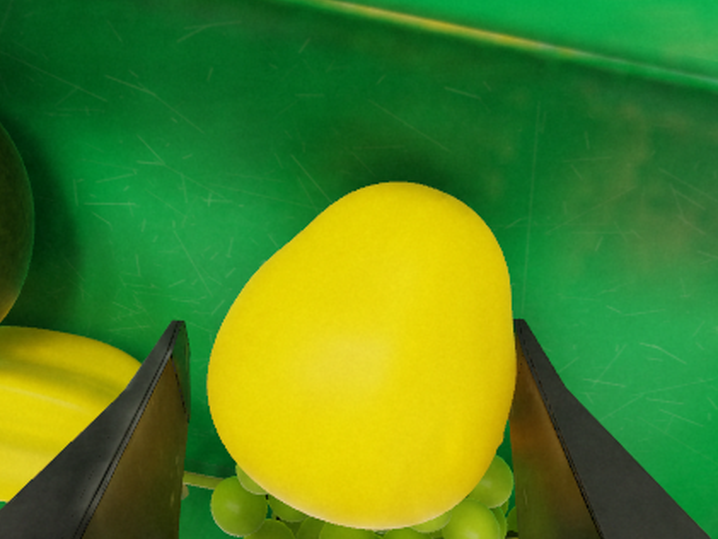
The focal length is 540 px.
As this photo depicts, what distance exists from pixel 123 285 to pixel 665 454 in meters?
0.206

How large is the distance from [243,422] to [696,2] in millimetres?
104

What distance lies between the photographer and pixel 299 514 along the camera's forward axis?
18.0cm

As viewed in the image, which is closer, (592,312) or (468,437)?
(468,437)

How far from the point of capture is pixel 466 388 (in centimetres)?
11.4

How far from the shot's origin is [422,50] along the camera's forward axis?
12.9 centimetres

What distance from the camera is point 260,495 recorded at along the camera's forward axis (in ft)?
0.598

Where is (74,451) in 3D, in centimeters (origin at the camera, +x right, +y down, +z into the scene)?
(-5.8, 3.7, 10.9)

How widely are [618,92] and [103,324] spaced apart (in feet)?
0.613

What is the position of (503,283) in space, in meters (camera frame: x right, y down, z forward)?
(0.034, 0.004, 0.127)

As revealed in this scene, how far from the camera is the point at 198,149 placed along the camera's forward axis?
6.10 inches

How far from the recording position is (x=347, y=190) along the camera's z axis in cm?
15.5

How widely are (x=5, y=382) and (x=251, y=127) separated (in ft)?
0.382

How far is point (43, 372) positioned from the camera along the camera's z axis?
186mm

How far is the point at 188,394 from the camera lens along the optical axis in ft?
0.482

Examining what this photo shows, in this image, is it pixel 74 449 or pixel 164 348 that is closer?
pixel 74 449

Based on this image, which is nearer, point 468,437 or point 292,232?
point 468,437
